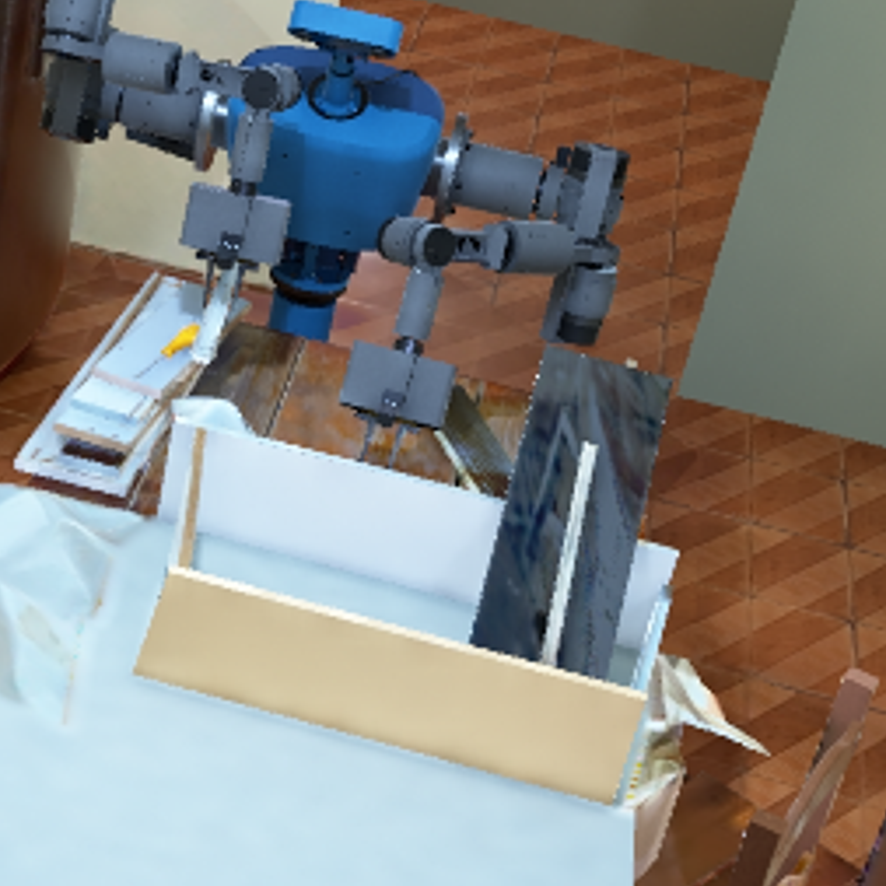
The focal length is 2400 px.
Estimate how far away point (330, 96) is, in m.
3.43
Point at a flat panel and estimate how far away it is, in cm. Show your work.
Position in the image: (548, 548)
Endpoints: (508, 495), (640, 529)
Apparent size = √((640 - 508)² + (529 - 495)²) = 136 px
Physical size ≈ 16.3 cm
Distance = focal length · physical size / apparent size = 2400 · 16.3 / 136 = 287.6 cm
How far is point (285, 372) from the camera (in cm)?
347.4
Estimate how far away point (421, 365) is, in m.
3.10
